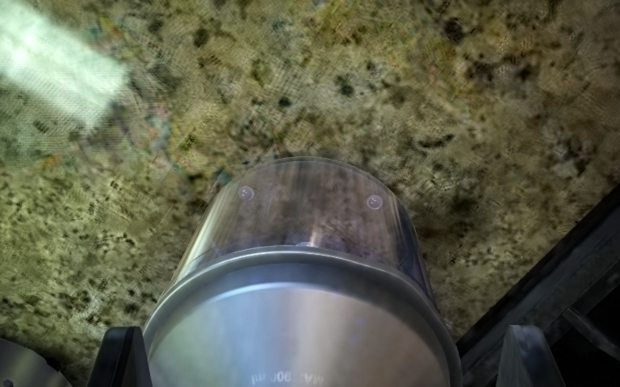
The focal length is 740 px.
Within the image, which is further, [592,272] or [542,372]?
[592,272]

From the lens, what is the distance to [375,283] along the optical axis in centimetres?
28.6

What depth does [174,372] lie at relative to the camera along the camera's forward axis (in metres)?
0.28

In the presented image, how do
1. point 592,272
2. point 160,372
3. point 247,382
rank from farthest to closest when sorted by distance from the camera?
point 592,272 > point 160,372 > point 247,382

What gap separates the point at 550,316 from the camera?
401mm

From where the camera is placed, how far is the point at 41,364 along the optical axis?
447 millimetres

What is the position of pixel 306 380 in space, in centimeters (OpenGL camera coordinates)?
(-0.1, -6.7, -26.5)

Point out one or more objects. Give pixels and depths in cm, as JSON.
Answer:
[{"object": "clear container", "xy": [277, 198], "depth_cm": 33.1}]

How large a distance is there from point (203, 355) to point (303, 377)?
0.04 meters

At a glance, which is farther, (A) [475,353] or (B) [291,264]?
(A) [475,353]

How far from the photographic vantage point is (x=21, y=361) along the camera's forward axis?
43.8cm

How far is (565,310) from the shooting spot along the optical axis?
39.9cm

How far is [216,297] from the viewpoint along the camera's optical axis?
27.8 centimetres

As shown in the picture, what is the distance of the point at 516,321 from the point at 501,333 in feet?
0.04

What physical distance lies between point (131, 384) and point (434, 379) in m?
0.17

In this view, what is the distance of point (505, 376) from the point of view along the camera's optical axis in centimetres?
14.6

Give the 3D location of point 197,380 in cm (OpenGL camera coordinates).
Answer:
(-4.2, -7.0, -27.7)

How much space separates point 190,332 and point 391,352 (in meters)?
0.07
